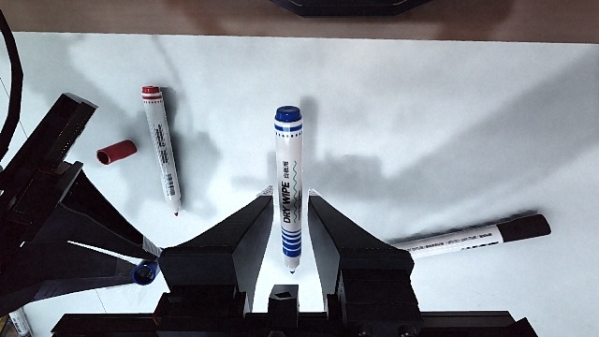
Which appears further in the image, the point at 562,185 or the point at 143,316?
the point at 562,185

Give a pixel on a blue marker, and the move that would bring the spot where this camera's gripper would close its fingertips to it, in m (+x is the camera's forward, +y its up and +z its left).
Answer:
(293, 227), offset (-0.002, -0.022, -0.002)

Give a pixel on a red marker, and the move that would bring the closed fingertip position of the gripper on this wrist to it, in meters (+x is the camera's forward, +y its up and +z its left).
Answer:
(173,198), offset (0.092, -0.014, 0.123)

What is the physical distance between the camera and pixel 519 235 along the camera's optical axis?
0.194 meters

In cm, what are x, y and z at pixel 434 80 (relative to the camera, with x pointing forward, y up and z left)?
(17.8, 6.1, -9.4)

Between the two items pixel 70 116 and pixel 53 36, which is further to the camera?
pixel 53 36

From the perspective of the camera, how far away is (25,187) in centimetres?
13.8

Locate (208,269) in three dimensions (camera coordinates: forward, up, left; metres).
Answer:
(0.094, -0.037, 0.034)

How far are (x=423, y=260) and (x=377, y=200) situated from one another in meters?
0.077

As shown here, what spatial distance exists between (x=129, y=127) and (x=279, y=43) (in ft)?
0.567

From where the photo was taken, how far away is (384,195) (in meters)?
0.222

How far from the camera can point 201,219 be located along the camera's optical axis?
0.282 m

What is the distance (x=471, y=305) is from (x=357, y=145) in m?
0.200

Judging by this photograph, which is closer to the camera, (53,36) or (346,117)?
(346,117)

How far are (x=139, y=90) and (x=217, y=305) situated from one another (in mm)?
216

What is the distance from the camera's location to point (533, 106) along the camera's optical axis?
171 millimetres

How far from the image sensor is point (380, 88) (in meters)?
0.187

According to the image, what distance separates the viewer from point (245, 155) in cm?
23.6

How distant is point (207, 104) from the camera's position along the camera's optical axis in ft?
0.730
